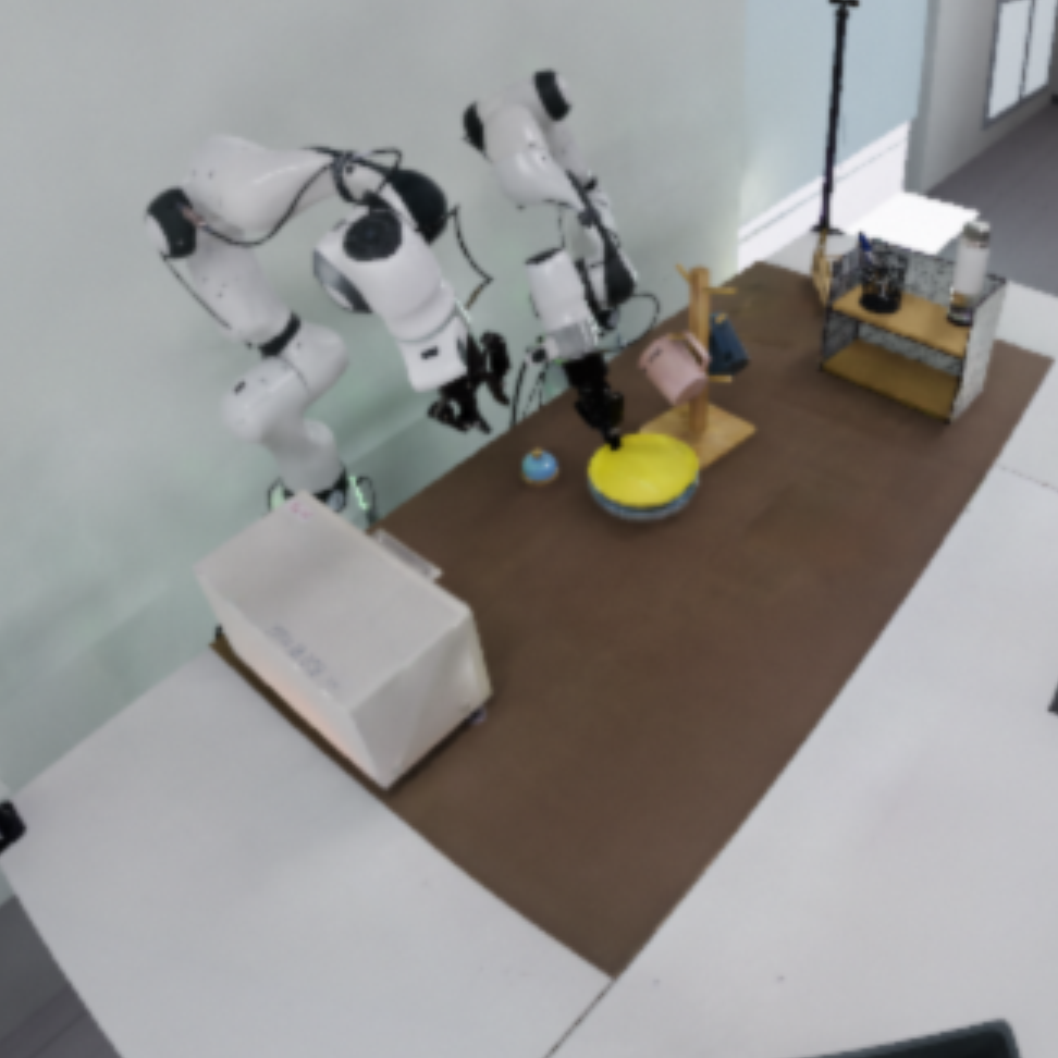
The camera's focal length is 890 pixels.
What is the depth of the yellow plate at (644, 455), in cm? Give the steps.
True span: about 17.8 cm
Edges: (588, 470), (694, 470)
Span in the image = 694 - 588 = 106 px
Distance = focal length * true span / span in the image = 890 * 17.8 / 106 = 149.5 cm
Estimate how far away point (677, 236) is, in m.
2.87
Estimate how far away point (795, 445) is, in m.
1.61
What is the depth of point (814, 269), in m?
2.14
